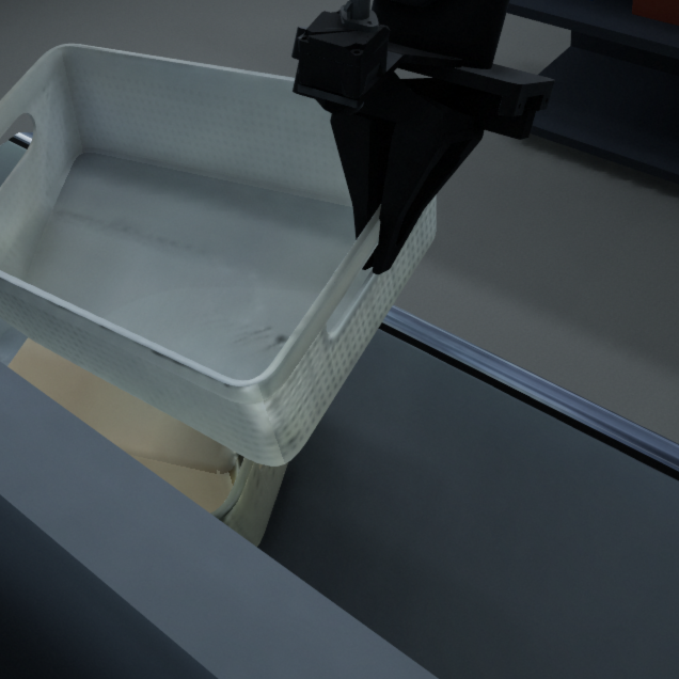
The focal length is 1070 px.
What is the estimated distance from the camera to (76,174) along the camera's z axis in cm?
65.5

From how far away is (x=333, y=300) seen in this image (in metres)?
0.45

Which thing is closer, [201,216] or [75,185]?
[201,216]

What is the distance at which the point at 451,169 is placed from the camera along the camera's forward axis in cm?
49.0

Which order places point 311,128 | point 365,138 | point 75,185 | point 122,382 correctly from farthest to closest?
point 75,185
point 311,128
point 122,382
point 365,138

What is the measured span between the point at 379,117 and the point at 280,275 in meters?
0.13

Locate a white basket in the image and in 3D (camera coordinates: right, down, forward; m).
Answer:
(246,234), at (-0.052, -0.058, 0.590)

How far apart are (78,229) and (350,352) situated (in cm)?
20.9

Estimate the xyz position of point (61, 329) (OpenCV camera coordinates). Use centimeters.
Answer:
(-13.3, -0.5, 50.4)

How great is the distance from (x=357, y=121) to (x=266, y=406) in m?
0.13

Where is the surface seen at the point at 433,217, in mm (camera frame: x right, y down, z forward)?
(48, -63, 550)

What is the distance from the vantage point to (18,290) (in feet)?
1.58

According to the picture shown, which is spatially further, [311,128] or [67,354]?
[311,128]

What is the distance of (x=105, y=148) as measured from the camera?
664mm

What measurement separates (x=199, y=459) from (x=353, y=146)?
21.2cm

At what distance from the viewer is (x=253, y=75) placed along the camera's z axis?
0.56 meters

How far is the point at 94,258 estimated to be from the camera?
0.60m

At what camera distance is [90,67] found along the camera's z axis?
622mm
